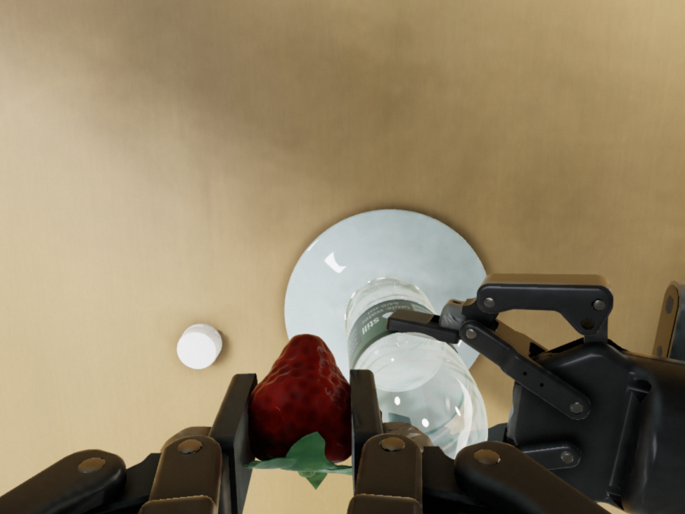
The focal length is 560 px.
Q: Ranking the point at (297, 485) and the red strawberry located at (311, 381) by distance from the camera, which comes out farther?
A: point at (297, 485)
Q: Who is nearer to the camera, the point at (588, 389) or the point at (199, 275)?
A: point at (588, 389)
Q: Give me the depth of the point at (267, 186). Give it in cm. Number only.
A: 40.5
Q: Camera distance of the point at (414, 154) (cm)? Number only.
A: 40.1
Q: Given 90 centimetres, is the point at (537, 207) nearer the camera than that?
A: Yes
